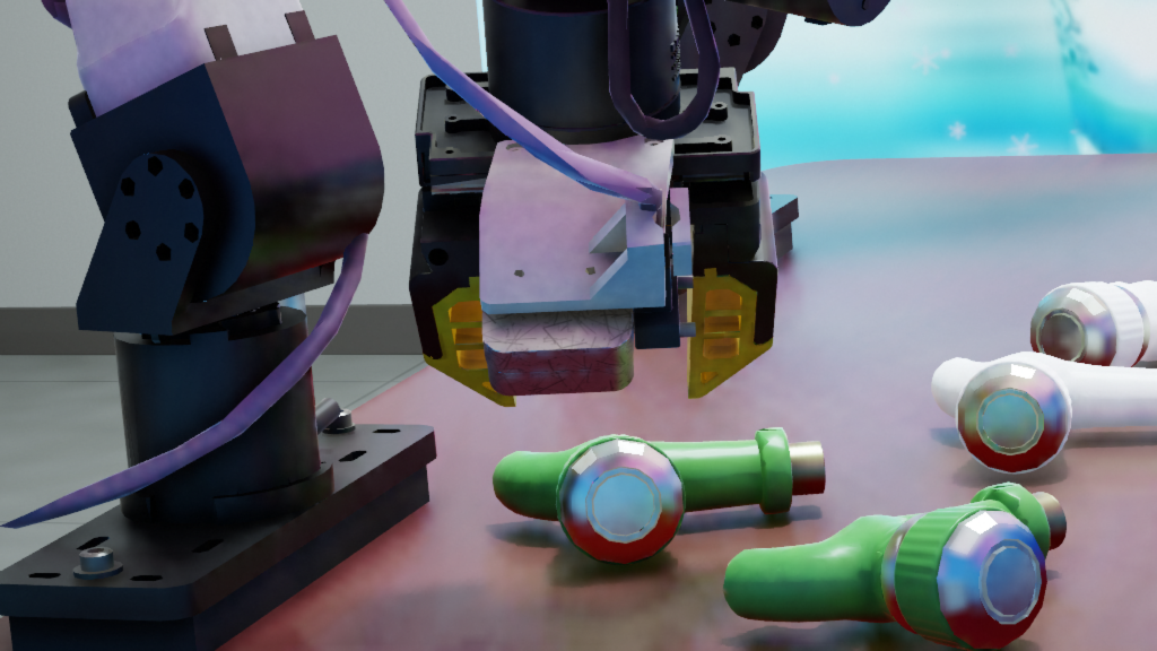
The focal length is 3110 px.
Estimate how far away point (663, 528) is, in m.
0.98
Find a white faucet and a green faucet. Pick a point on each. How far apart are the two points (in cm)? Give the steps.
White faucet: at (1025, 430), depth ≈ 104.6 cm
Green faucet: at (606, 522), depth ≈ 97.4 cm
Gap in the image plane ≈ 14.4 cm
Depth gap = 104.6 − 97.4 = 7.2 cm
Straight-line distance = √(gap in the image plane² + depth gap²) = √(14.4² + 7.2²) = 16.1 cm
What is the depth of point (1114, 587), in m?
0.93
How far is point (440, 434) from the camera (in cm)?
118.9
